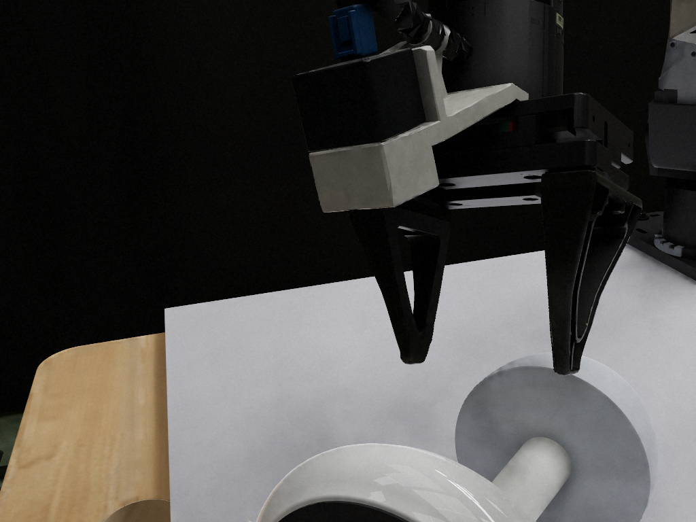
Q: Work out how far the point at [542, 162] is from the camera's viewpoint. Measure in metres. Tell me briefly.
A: Roughly 0.270 meters from the viewpoint.
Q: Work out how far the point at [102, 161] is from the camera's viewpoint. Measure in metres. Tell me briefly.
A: Roughly 1.414 meters from the viewpoint.
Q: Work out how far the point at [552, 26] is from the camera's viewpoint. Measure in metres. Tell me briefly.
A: Roughly 0.302 meters from the viewpoint.
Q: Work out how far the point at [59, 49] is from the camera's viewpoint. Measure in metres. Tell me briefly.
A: Roughly 1.318 meters from the viewpoint.
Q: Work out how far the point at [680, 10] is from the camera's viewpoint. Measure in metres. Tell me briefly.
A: Roughly 0.205 meters from the viewpoint.
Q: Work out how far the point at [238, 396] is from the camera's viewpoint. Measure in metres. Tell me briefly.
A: Roughly 0.498 meters from the viewpoint.
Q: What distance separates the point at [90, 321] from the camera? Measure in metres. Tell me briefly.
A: Depth: 1.563 meters.
